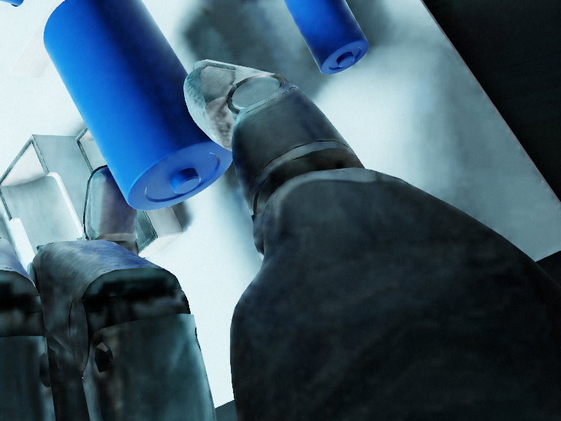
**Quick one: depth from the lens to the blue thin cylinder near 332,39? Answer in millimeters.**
122 mm

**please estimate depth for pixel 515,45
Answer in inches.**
4.7 in

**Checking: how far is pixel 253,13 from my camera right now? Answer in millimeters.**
152 mm

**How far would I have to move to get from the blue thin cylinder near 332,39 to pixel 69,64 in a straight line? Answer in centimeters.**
7.3 cm

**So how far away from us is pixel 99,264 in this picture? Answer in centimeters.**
7.1 cm

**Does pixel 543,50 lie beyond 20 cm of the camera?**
no

